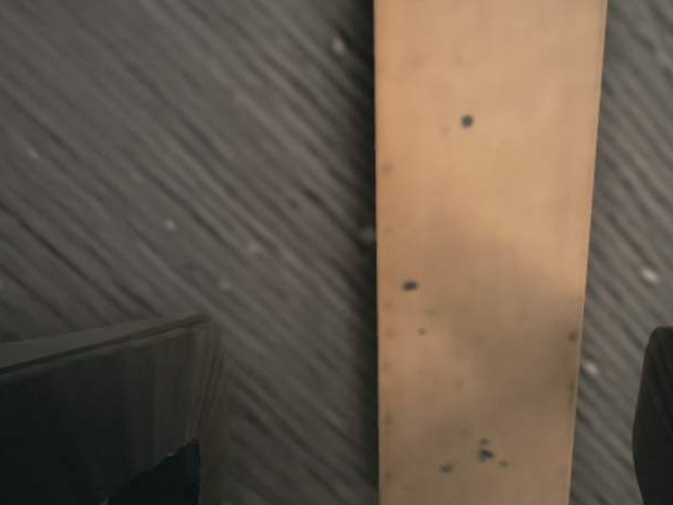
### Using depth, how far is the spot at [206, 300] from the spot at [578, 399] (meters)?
Best guess: 0.053 m.

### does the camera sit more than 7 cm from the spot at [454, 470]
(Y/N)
Y

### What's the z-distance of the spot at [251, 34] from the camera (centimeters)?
Looks like 11.5 cm.

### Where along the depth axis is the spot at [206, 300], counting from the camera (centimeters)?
It's about 12.9 cm away.

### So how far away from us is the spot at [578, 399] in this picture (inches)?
Depth: 5.2 in.

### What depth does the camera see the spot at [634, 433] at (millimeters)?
About 101 mm from the camera.

